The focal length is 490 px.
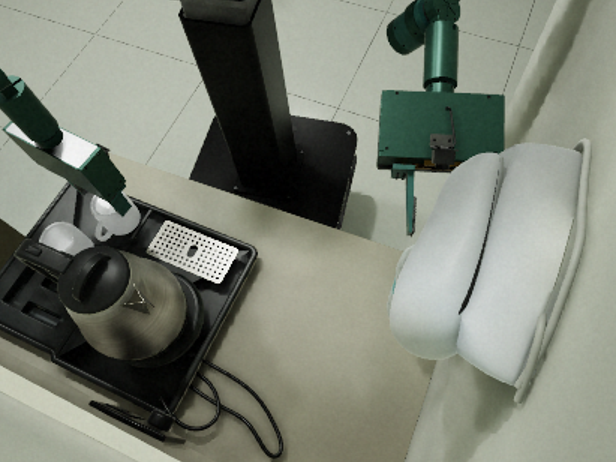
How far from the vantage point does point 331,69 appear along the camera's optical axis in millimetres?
2125

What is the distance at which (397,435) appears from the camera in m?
0.74

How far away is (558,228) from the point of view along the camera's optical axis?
27.7 cm

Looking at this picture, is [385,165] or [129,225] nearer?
[385,165]

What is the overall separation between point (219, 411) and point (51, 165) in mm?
451

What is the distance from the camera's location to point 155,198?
0.96 meters

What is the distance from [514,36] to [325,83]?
0.87m

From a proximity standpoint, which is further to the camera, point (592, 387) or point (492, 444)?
point (492, 444)

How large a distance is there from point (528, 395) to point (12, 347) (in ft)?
2.84

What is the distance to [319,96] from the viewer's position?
81.27 inches

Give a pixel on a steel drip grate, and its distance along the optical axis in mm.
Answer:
[191,239], 883 mm

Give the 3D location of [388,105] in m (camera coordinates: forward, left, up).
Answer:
(0.601, -0.100, 0.155)

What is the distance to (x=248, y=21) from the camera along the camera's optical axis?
0.89 metres

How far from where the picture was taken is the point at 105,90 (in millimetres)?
2157

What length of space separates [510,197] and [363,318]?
0.55 meters

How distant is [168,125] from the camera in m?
2.05

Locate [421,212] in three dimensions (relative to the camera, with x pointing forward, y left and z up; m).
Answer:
(1.794, -0.423, 0.069)

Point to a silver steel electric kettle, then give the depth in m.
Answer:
(141,315), 0.679 m

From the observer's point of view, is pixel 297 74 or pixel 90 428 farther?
pixel 297 74
